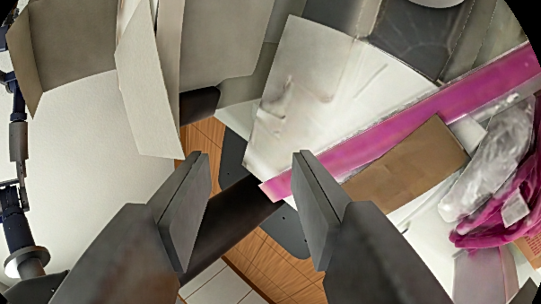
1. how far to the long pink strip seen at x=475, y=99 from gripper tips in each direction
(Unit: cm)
15.6 cm to the right, 4.9 cm up, 1.1 cm forward
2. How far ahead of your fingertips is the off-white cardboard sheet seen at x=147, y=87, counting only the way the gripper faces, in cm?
3.5 cm
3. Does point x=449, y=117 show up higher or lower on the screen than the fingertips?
higher
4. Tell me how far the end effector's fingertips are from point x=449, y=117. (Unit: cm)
15.0 cm
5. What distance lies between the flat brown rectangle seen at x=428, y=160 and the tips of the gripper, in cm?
14.2 cm
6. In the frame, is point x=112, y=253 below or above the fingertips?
below
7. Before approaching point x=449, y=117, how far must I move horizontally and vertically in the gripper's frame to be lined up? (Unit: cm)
14.4 cm to the right, 3.1 cm up
